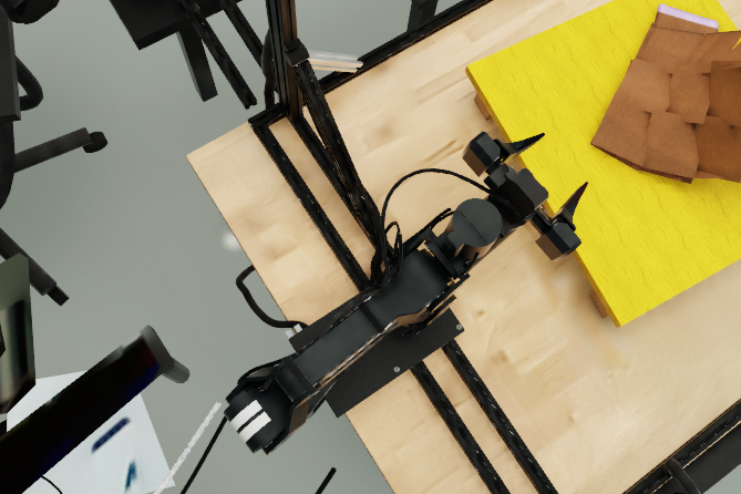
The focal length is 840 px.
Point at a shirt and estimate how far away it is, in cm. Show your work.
Position in the image: (677, 133)
Edges: (689, 183), (723, 32)
Span in pixels = sqrt((723 - 689)^2 + (183 - 32)^2) = 155 px
Actual span ≈ 22.1 cm
Distance = focal length * actual span / span in pixels = 840 * 22.1 / 155 = 119.8 cm
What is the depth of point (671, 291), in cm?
115.5
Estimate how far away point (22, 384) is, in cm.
123.5
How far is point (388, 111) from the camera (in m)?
1.313
